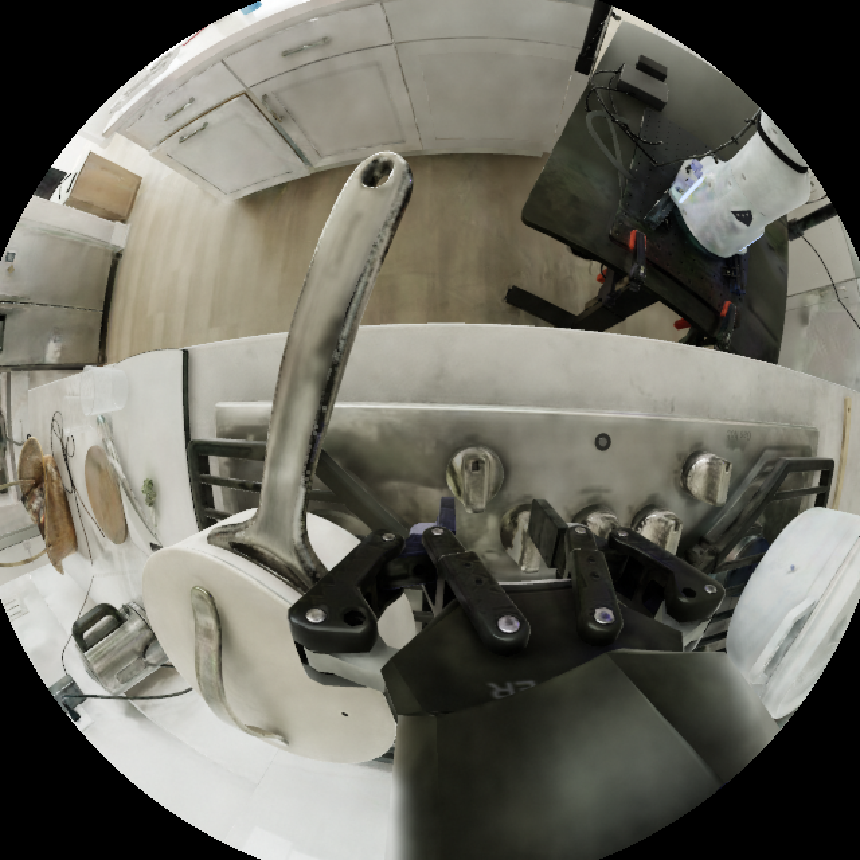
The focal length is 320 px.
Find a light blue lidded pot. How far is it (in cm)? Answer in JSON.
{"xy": [743, 602], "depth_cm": 17.7}
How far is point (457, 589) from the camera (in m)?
0.082
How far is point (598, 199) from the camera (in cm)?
38.8
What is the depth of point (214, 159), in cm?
74.6
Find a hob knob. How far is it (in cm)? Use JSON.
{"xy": [466, 480], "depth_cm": 21.2}
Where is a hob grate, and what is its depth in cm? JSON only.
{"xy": [766, 489], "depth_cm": 18.6}
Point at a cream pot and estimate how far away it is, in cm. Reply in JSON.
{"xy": [258, 538], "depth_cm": 13.0}
